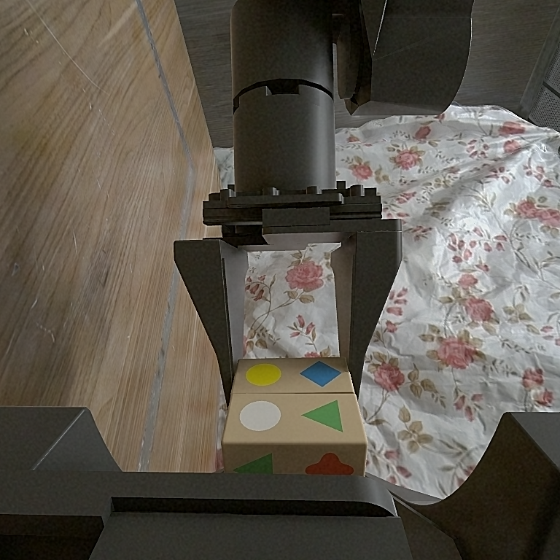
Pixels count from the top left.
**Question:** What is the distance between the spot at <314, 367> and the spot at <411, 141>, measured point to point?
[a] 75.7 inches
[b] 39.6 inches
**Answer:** [b] 39.6 inches

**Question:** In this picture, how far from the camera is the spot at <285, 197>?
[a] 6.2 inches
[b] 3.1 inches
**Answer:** [a] 6.2 inches

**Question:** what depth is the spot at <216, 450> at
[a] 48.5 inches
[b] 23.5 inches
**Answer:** [b] 23.5 inches

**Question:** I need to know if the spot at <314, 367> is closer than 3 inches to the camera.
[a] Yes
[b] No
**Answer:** [b] No

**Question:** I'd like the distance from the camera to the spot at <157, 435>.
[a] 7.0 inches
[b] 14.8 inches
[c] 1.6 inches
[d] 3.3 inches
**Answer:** [b] 14.8 inches

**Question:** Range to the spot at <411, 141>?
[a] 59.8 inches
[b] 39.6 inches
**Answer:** [b] 39.6 inches

